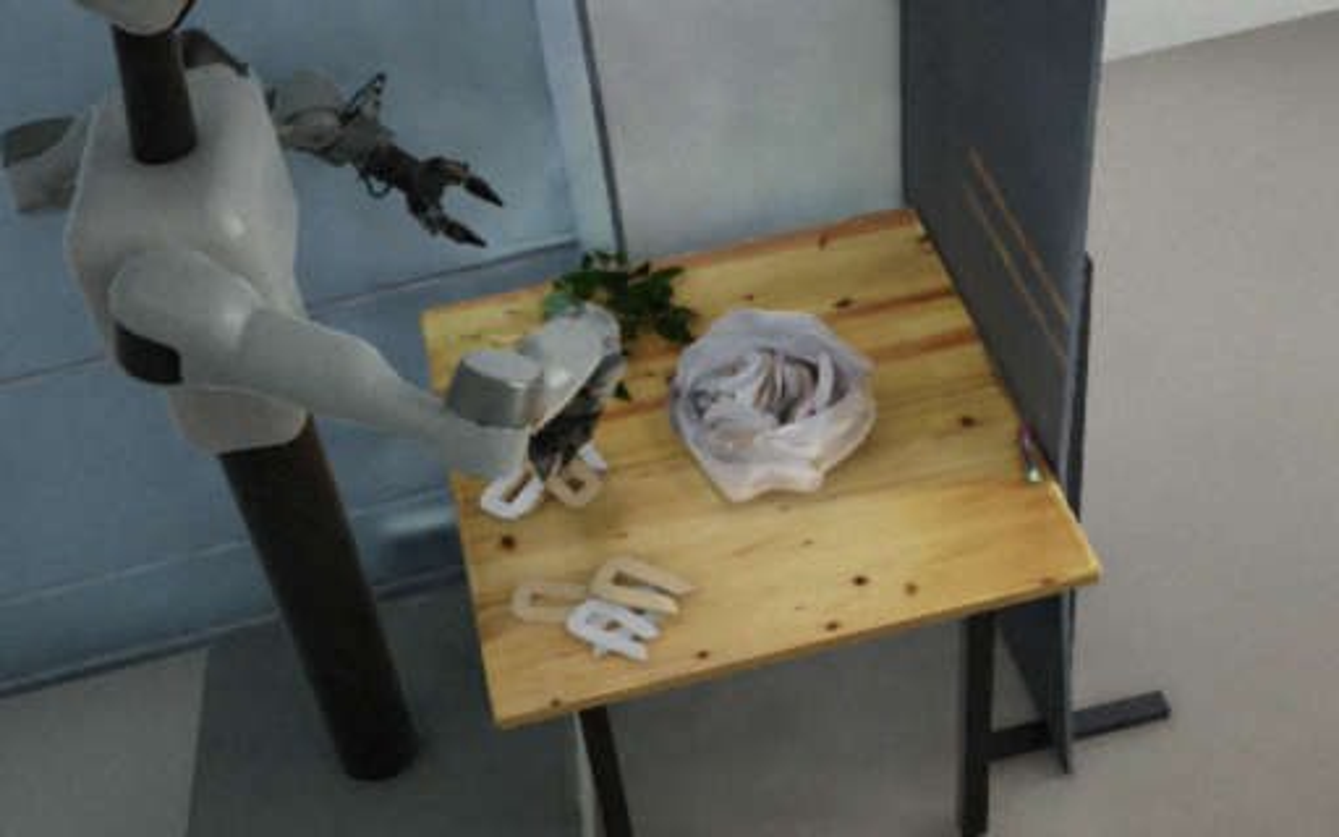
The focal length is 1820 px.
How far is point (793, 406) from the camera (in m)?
2.428
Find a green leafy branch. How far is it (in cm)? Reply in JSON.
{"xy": [644, 304], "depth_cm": 268.7}
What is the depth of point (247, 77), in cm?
215.6
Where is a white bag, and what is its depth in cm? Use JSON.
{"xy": [846, 425], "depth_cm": 239.7}
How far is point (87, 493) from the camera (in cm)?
295.6
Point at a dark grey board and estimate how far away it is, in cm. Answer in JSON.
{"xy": [1034, 126], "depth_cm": 217.8}
